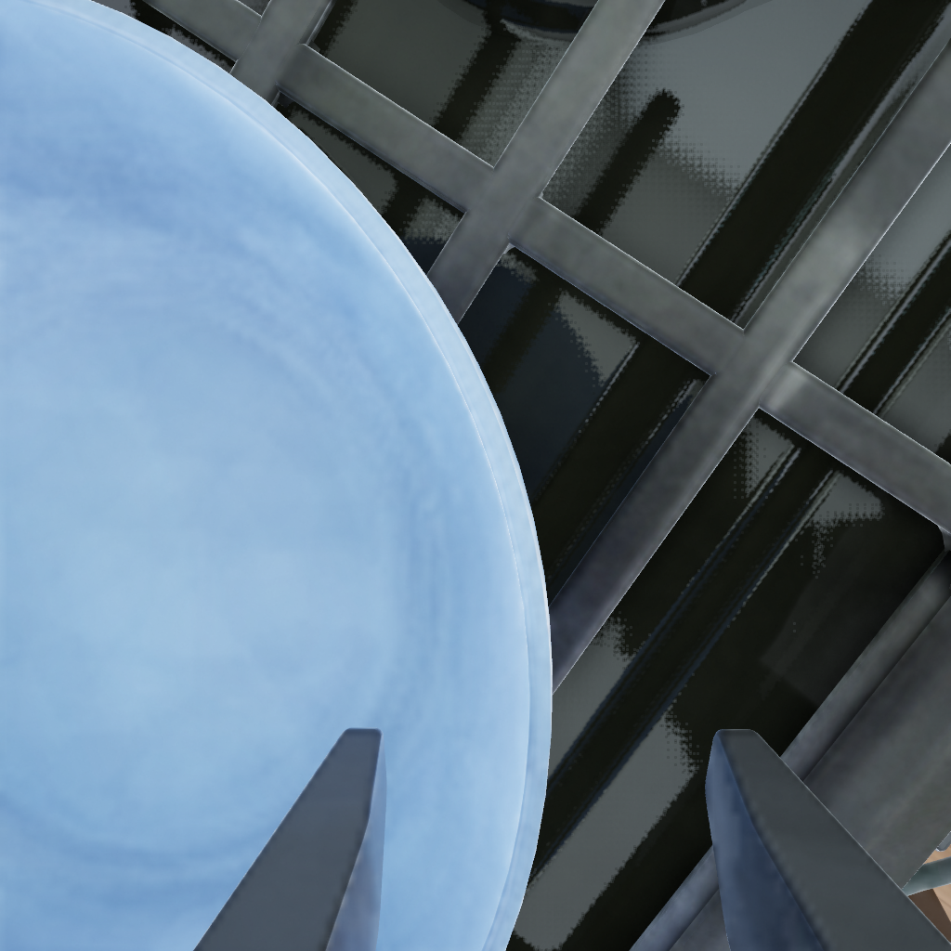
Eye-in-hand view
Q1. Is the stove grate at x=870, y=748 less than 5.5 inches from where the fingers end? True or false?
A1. True.

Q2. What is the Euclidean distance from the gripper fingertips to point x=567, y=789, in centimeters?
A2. 11.3 centimeters.

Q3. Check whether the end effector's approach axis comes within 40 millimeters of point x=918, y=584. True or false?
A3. False.

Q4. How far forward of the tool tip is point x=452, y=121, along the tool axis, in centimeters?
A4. 16.2 centimeters.

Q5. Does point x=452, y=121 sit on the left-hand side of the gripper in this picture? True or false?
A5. True.

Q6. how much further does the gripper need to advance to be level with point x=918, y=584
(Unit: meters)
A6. 0.061 meters.

